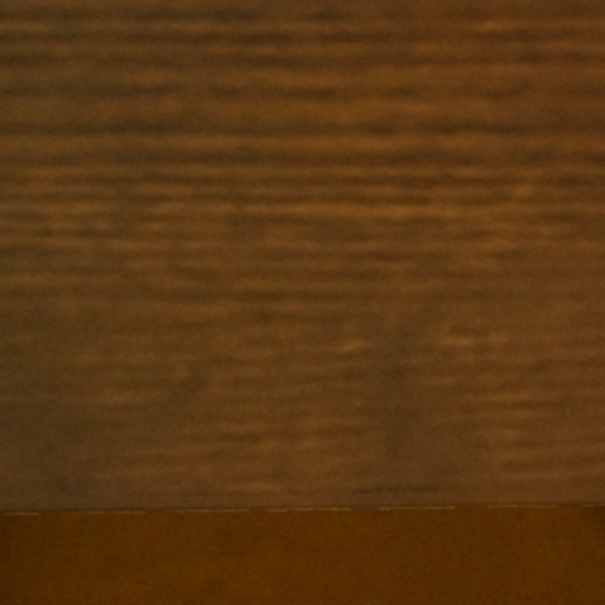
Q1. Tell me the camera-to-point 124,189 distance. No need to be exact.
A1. It's 46 cm away.

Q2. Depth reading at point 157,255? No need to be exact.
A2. Around 46 cm.

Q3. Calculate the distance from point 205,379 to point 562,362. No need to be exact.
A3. 4 cm or so.

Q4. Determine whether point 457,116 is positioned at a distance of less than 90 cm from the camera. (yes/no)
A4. Yes

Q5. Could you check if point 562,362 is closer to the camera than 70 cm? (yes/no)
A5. Yes

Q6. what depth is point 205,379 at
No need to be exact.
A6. Somewhere near 47 cm.

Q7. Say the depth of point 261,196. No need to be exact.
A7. 46 cm or so.

